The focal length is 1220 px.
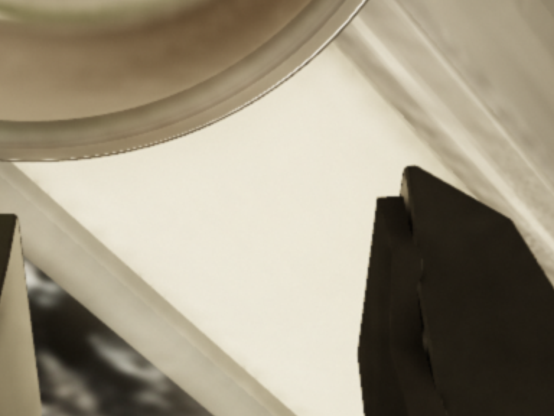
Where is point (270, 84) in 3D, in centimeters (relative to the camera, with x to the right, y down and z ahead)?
(-0.1, -1.3, 13.3)

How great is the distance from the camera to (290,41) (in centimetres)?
13.0

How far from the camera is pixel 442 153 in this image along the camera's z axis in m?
0.18

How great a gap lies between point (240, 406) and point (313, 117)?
0.180 ft

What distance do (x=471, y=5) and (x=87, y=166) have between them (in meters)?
0.07

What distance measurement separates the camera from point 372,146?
180 millimetres

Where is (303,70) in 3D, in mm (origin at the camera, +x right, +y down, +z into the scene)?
(4, -19, 173)

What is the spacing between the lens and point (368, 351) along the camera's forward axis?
0.10 meters

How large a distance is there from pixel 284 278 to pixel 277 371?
20 mm

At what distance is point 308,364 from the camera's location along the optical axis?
205mm

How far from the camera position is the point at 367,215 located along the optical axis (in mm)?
187

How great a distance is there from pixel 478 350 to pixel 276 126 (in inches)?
4.07

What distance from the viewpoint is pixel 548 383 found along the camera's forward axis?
76 millimetres

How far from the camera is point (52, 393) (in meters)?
0.20

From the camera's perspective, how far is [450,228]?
0.288 ft

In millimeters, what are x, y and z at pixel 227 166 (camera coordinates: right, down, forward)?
(-7, -6, 182)

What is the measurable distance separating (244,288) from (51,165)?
1.46 inches
